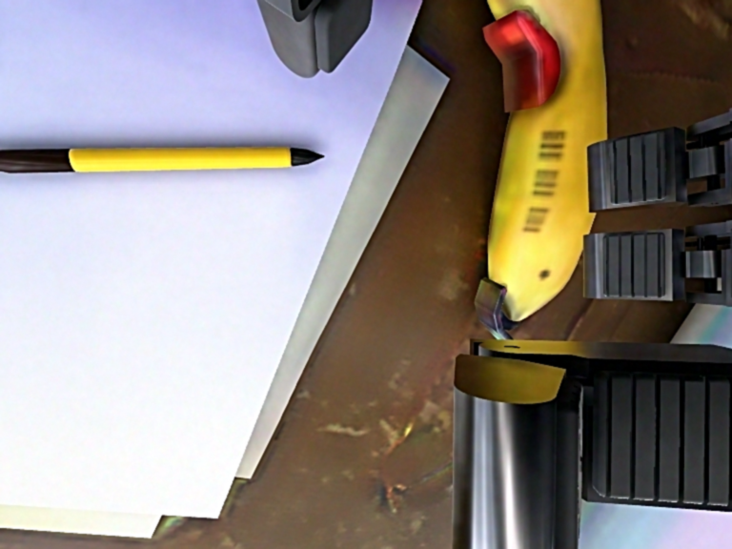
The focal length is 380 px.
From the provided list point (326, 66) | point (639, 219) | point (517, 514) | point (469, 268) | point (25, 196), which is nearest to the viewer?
point (517, 514)

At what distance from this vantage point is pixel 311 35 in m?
0.081

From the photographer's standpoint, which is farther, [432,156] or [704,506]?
[432,156]

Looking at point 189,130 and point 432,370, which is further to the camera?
point 432,370

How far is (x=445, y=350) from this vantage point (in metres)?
0.242

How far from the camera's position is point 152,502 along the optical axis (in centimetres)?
20.2

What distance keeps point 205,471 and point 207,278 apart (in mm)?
110

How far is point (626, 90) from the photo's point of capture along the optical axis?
229 mm

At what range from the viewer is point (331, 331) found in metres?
0.212

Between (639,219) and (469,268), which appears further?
(639,219)

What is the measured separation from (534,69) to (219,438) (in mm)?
242

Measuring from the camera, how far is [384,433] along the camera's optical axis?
0.805ft

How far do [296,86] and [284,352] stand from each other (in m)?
0.132

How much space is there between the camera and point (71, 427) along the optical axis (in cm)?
17.8

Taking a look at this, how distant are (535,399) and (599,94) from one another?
7.17 inches

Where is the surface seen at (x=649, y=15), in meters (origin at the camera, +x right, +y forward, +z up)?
(0.165, 0.219, 0.150)

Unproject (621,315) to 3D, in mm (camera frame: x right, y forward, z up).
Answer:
(193, 285, -31)

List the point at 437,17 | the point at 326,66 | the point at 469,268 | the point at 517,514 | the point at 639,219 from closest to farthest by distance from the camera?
1. the point at 517,514
2. the point at 326,66
3. the point at 437,17
4. the point at 469,268
5. the point at 639,219

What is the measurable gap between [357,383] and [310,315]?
5.7 centimetres

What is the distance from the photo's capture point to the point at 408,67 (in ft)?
0.598

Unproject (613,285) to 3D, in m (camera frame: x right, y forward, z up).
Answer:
(0.082, 0.126, -0.004)

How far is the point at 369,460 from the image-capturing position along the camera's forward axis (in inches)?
9.76

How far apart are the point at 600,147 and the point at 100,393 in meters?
0.232
